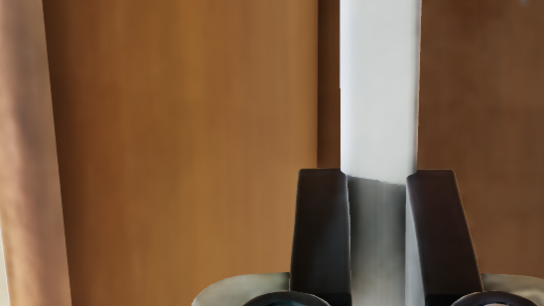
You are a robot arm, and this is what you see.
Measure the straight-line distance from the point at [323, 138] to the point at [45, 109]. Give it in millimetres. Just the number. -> 177
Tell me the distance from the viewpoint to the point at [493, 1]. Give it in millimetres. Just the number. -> 287
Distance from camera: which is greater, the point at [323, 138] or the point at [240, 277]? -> point at [323, 138]
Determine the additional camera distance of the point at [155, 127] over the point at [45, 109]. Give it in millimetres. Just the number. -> 39
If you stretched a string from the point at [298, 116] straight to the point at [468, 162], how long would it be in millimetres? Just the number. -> 55
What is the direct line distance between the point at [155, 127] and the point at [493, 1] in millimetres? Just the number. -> 136
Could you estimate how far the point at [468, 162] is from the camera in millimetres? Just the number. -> 309
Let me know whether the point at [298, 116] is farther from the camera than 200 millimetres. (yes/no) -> yes
